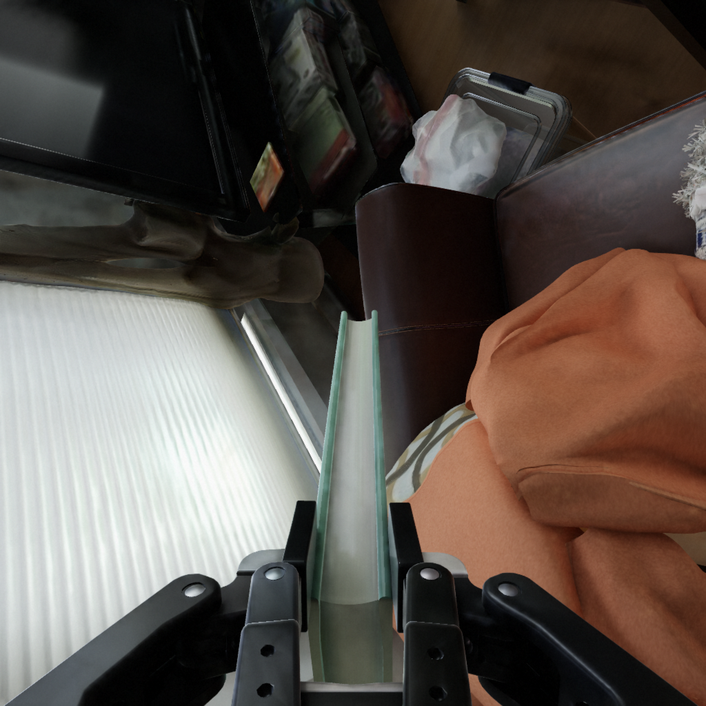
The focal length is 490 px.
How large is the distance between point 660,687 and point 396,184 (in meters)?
0.76

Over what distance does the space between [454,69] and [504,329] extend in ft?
4.34

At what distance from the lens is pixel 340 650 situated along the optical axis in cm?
16.2

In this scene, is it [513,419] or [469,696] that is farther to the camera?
[513,419]

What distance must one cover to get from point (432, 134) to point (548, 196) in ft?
1.43

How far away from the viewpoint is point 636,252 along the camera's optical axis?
0.56 m

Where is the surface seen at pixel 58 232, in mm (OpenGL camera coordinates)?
(-706, 290, -1188)

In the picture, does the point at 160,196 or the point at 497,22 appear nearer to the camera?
the point at 160,196

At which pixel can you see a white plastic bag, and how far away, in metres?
(445, 153), 1.057 metres

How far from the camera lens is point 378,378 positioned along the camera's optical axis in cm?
26.6

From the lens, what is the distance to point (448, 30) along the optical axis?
1.56 metres

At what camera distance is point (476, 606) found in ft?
0.40

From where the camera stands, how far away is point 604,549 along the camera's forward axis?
0.34 metres

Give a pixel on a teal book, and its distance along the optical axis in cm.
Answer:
[348, 482], 20.2 cm

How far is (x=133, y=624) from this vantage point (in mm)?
107

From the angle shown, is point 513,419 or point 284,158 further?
point 284,158

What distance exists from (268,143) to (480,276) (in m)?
0.74

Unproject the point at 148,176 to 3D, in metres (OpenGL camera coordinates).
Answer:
(-0.466, 0.404, -1.129)

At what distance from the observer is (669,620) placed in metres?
0.32
